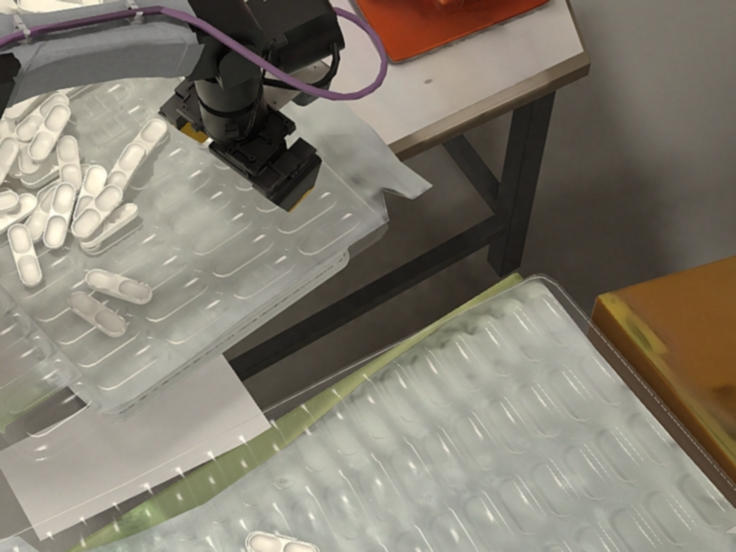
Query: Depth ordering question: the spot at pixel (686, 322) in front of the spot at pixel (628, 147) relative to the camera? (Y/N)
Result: Y
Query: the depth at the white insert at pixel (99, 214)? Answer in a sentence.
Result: It's roughly 2.27 m from the lens.
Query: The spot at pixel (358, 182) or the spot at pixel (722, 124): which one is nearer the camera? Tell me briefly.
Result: Looks like the spot at pixel (358, 182).
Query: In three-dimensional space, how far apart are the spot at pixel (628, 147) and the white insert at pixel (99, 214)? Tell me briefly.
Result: About 0.96 m.
